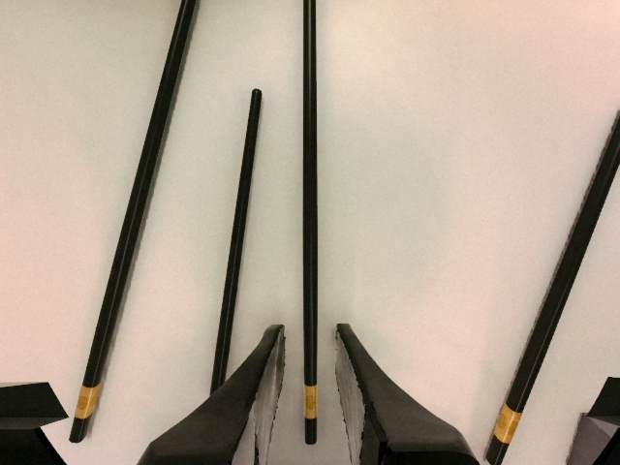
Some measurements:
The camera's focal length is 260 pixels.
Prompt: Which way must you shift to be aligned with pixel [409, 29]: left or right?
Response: right

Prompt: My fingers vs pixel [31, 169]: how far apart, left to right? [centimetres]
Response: left by 12.1 centimetres

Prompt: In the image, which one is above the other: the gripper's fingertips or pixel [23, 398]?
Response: the gripper's fingertips

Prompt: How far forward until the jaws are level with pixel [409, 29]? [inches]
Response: about 0.9 inches

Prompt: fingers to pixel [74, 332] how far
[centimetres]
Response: about 11.8 centimetres

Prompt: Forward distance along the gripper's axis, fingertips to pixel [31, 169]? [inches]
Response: about 0.6 inches

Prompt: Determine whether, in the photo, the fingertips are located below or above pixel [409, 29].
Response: below

